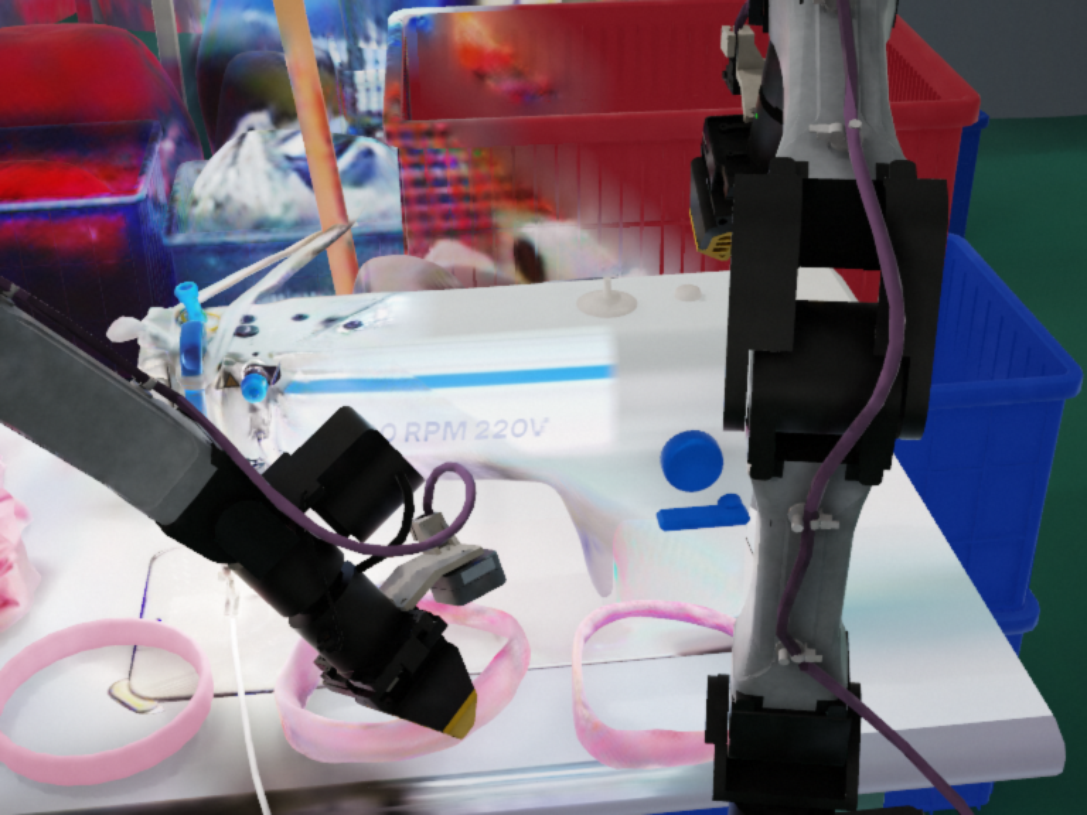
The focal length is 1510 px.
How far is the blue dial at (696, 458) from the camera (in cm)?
107.2
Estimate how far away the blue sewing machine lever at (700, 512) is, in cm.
111.6
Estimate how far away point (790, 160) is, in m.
0.66
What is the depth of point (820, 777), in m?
0.87
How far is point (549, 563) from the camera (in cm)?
122.1
